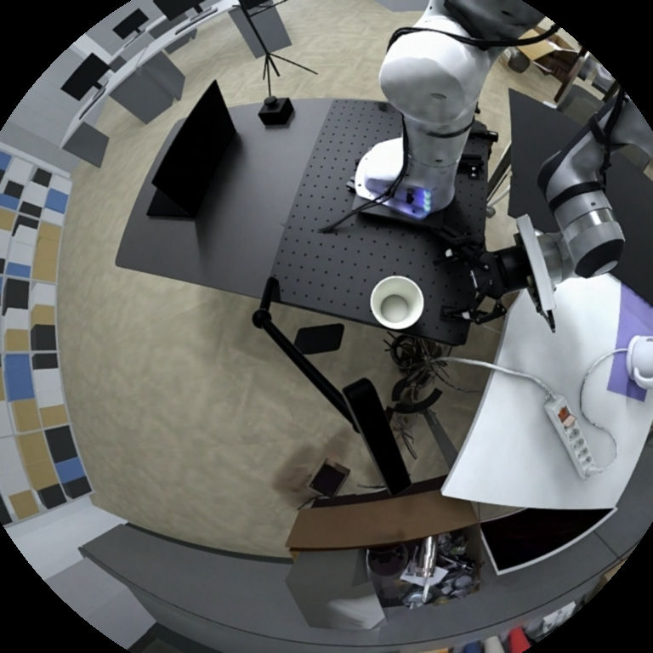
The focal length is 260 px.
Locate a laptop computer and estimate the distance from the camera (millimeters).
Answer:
(204,155), 563 millimeters

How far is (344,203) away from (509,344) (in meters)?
0.51

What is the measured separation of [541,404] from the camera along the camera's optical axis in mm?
474

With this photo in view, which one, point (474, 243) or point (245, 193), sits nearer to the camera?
point (474, 243)

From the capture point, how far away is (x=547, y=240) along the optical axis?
0.963ft

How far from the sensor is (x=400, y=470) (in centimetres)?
27.4

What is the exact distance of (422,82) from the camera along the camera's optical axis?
15.3cm

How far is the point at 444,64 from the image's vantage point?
130 mm

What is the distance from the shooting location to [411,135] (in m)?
0.31

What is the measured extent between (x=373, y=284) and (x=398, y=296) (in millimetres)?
58

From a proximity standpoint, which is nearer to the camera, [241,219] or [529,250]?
[529,250]

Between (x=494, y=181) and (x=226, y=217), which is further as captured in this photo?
(x=494, y=181)

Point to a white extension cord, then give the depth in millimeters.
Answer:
(562,417), 424 millimeters

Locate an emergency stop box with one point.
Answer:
(278, 109)

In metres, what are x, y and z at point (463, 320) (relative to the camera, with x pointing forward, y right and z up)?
(0.503, 0.291, 0.014)

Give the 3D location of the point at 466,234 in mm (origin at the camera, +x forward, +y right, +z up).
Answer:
(488, 303, 200)

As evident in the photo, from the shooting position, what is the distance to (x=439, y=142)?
29.1 centimetres

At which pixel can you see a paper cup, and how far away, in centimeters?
(404, 311), 52.6 centimeters

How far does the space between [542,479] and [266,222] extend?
101.4cm

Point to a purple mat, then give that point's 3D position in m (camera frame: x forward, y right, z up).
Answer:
(623, 332), at (0.404, 0.866, -0.019)

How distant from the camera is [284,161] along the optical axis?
613 millimetres

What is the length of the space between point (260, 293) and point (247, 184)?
32.3 cm
